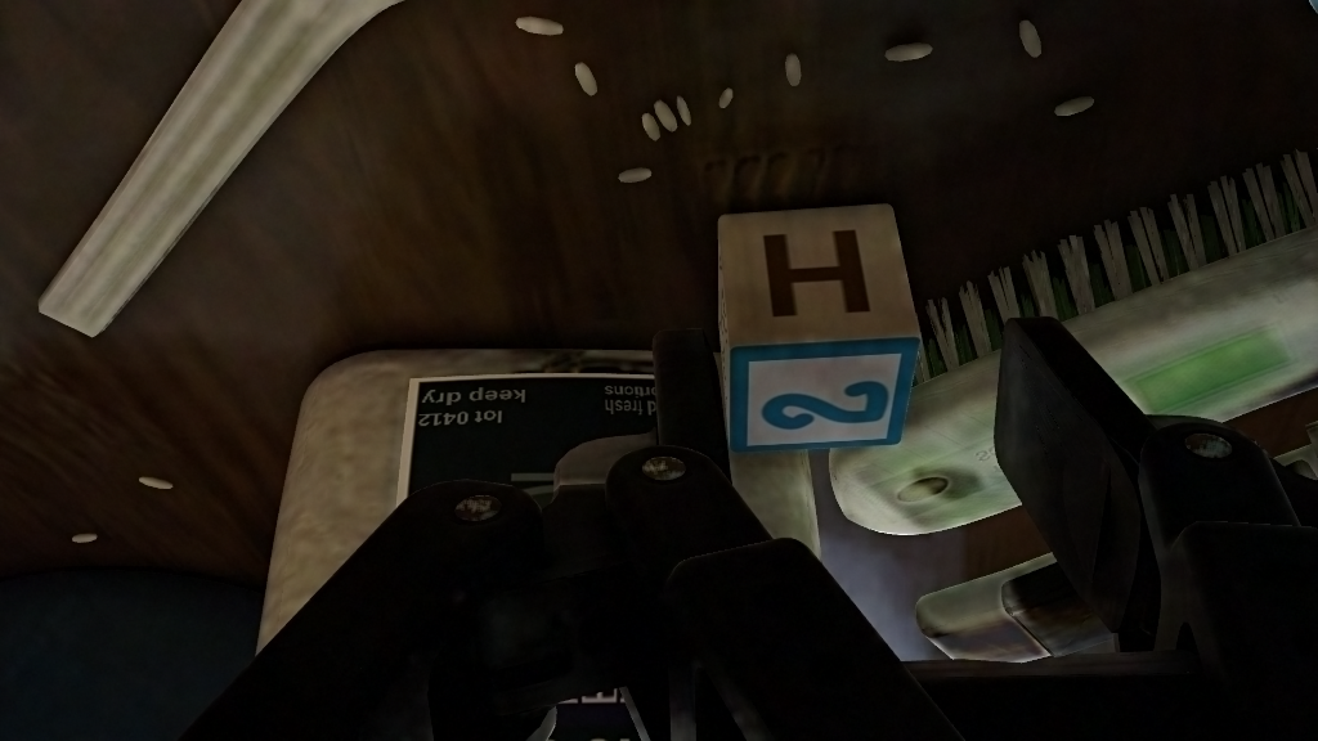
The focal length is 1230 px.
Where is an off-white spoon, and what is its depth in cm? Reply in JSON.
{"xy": [170, 183], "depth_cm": 19.7}
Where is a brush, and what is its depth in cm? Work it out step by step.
Location: (1238, 310)
Endpoints: (1172, 231), (1241, 415)
Apparent span = sqrt((1241 - 1172)^2 + (415 - 231)^2) = 197 px
Actual span: about 3.4 cm
Depth = focal length * actual span / apparent span = 1230 * 3.4 / 197 = 21.2 cm
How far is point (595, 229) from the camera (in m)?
0.21
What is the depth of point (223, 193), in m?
0.20
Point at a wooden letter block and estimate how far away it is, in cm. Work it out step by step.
Location: (828, 310)
Endpoints: (811, 208), (827, 448)
Apparent span = sqrt((827 - 811)^2 + (448 - 208)^2) = 241 px
Actual span: about 4.1 cm
Depth = focal length * actual span / apparent span = 1230 * 4.1 / 241 = 20.9 cm
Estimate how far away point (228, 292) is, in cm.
22.4
